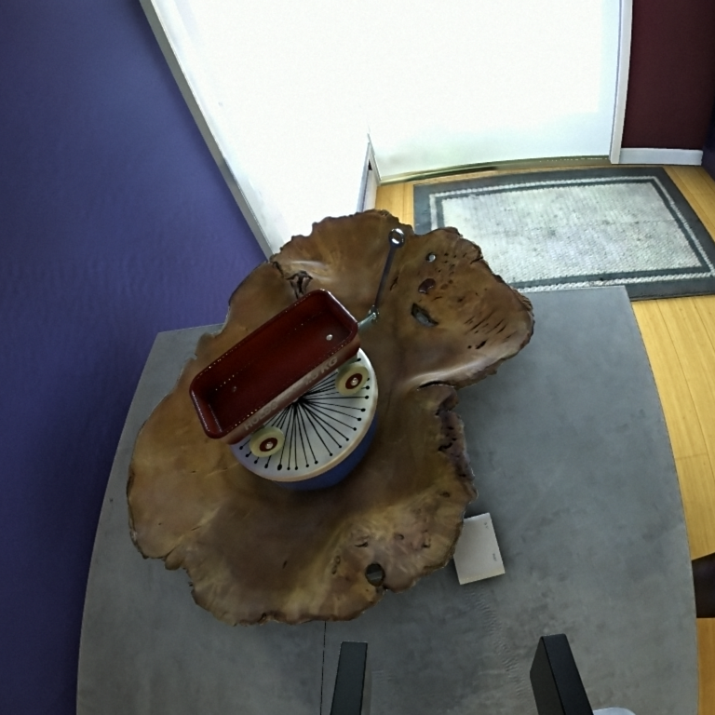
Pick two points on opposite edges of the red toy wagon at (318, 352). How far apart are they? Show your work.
True size ≈ 6.3 cm
Opposite edges: (285, 308), (349, 394)
Apparent size = √((349 - 285)² + (394 - 308)²) = 107 px
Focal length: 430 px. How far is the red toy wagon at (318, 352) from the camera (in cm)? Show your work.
Depth = focal length · true size / apparent size = 430 · 6.3 / 107 = 25.3 cm
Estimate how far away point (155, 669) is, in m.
0.205
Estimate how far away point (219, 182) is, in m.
0.566
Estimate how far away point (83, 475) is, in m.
0.298
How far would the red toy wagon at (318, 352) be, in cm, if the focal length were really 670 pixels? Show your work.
Depth = focal length · true size / apparent size = 670 · 6.3 / 107 = 39.4 cm
